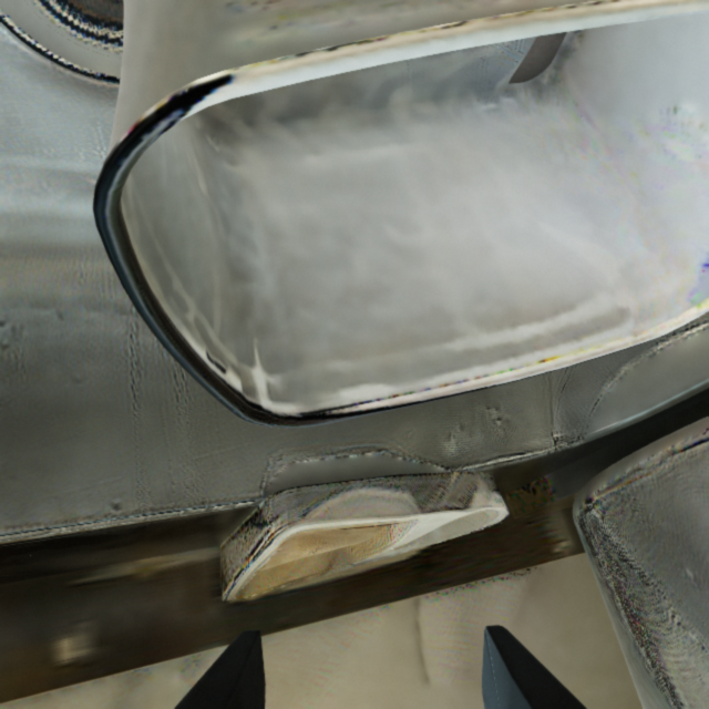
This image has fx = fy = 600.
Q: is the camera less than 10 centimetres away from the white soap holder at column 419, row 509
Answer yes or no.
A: No
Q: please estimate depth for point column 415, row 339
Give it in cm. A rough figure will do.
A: Approximately 21 centimetres.
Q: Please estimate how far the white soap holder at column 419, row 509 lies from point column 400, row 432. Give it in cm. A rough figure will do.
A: 6 centimetres
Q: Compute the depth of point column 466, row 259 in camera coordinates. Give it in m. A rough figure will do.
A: Maybe 0.23 metres.
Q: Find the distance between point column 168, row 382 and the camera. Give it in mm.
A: About 307 millimetres.
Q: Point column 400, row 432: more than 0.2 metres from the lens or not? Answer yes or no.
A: Yes
